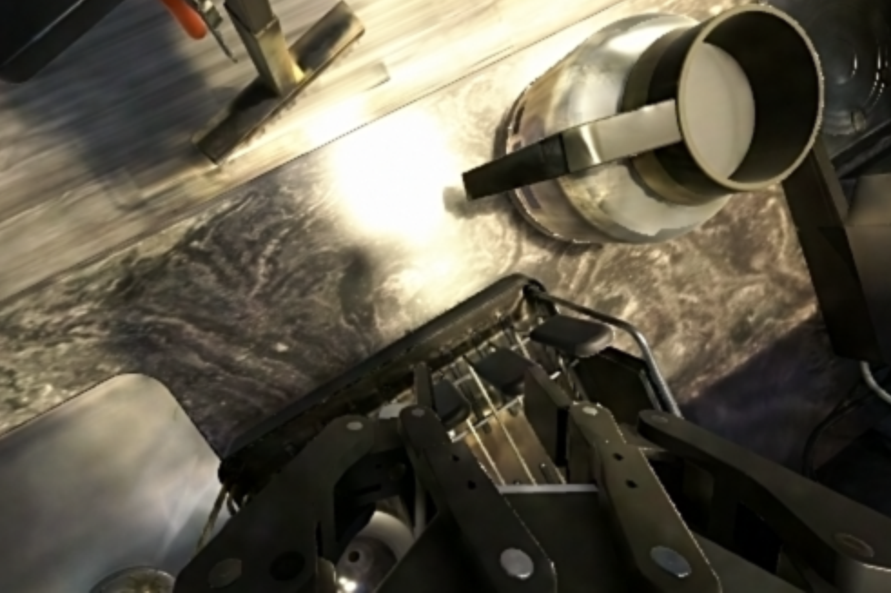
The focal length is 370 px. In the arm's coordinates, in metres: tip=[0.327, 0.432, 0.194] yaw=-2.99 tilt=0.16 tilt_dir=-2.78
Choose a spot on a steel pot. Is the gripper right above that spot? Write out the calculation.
Steel pot: at (721, 87)
Spot straight below the gripper: (406, 303)
Offset right in the picture ≈ 0.234 m
Offset up in the picture ≈ 0.180 m
Picture right, in the arm's axes = (cos(yaw), sin(yaw)) = (cos(-2.99), sin(-2.99)) = (-0.989, -0.151)
Picture up, in the arm's axes = (-sin(yaw), cos(yaw)) = (0.151, -0.989)
Move = offset right × picture right + offset up × picture up = 0.234 × (-0.989, -0.151) + 0.180 × (0.151, -0.989) = (-0.204, -0.213) m
Target = tip + move = (0.327, 0.432) + (-0.204, -0.213) = (0.123, 0.219) m
Length of the move = √((-0.204)² + (-0.213)²) = 0.295 m
Lined up (within 0.02 m)? 0.295 ≥ 0.02, so no
